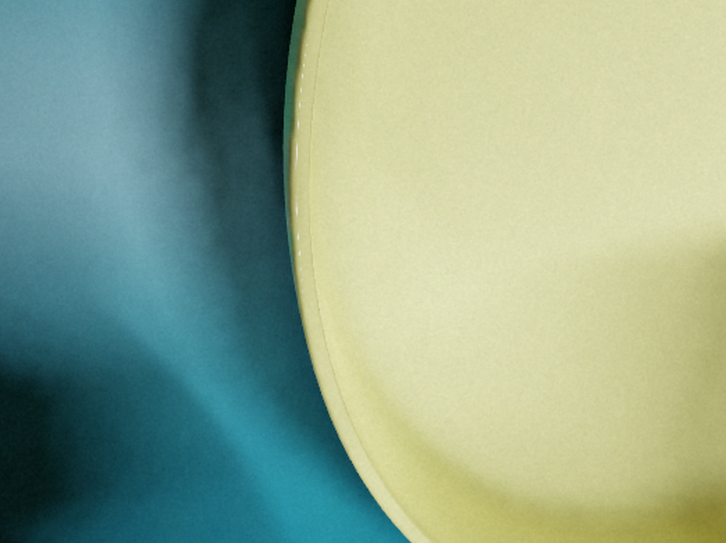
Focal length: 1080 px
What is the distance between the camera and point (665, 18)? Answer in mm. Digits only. 155
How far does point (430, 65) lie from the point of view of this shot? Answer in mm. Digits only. 140
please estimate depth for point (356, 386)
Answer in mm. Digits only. 147
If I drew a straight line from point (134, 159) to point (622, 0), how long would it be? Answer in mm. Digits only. 70
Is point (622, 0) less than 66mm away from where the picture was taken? No.
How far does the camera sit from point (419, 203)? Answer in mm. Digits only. 148
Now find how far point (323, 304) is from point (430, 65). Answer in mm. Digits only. 34
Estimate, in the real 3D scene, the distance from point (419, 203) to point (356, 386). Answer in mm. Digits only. 27
